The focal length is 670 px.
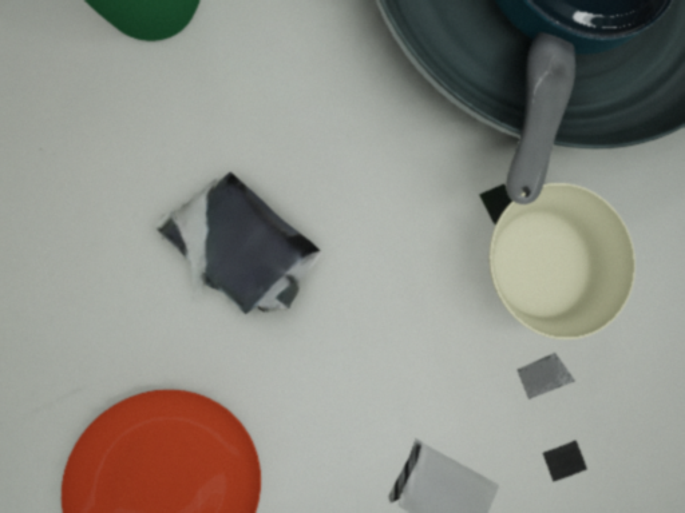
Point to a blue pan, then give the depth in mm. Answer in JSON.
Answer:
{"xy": [546, 92], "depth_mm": 355}

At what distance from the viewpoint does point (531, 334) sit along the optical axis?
386 millimetres

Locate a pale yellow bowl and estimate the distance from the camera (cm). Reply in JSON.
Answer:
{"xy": [570, 229], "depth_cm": 38.7}

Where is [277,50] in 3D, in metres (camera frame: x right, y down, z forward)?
(-0.036, -0.115, 0.376)

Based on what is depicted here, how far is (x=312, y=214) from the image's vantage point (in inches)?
14.57

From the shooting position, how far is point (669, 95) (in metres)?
0.400

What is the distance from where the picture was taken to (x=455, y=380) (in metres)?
0.375

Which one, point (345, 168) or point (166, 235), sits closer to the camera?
point (166, 235)

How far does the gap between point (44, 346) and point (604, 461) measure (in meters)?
0.312

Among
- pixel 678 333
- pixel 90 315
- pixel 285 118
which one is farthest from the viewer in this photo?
pixel 678 333

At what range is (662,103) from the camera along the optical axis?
398 mm

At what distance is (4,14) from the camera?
0.352m

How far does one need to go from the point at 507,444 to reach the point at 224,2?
0.292m

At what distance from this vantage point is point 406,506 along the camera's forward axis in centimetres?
36.3

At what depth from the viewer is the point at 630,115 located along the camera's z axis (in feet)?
1.298

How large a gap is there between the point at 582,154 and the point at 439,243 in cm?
10.6

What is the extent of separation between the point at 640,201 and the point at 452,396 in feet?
0.542

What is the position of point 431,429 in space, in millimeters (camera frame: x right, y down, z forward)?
(49, 95, 370)

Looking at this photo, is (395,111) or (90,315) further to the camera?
(395,111)
